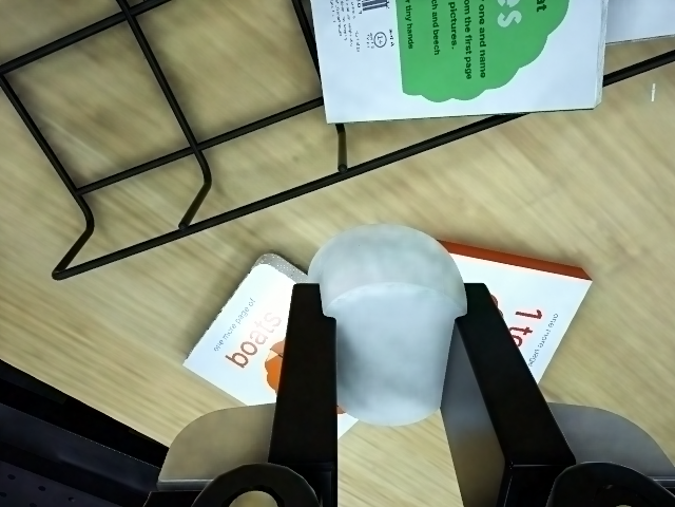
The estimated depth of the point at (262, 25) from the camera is 20.4 centimetres.
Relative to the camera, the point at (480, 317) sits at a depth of 7.2 centimetres.
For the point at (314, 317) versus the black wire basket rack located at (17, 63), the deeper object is the black wire basket rack located at (17, 63).
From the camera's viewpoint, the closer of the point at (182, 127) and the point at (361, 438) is the point at (182, 127).
